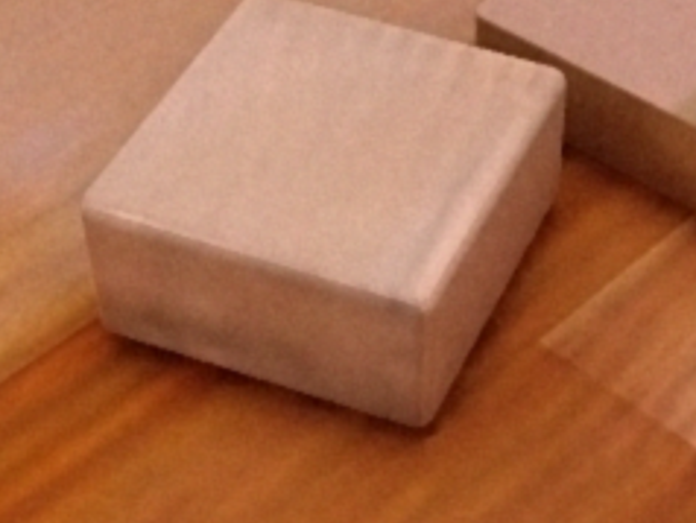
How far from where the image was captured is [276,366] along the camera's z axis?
0.455ft

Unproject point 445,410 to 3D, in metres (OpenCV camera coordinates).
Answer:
(0.008, 0.012, 0.140)

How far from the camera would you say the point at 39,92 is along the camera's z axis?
0.17 m

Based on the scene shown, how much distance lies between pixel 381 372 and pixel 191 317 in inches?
0.64

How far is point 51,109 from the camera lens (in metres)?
0.17

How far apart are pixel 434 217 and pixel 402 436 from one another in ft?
0.06

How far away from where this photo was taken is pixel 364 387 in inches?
5.35

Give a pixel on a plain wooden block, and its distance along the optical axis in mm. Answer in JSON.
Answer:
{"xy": [326, 168], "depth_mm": 138}

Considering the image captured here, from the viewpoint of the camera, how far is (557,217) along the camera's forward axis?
154mm

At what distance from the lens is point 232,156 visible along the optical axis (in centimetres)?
13.9

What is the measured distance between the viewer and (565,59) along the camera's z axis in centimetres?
15.4

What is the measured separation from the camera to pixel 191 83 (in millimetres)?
146

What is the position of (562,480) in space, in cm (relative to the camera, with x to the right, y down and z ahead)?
(1.6, 1.7, 13.4)
